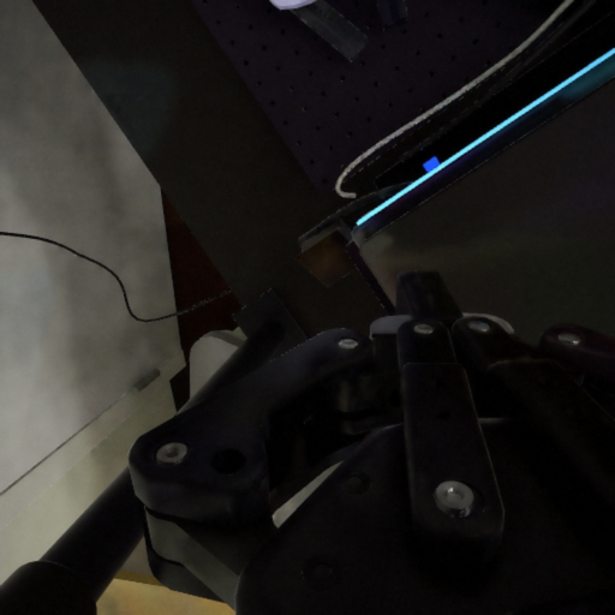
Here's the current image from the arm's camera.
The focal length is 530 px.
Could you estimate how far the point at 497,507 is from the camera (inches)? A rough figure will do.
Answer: approximately 3 inches
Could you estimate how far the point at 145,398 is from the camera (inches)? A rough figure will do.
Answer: approximately 53 inches
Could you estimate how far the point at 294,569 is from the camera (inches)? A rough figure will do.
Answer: approximately 3 inches
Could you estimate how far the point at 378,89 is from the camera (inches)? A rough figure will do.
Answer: approximately 22 inches
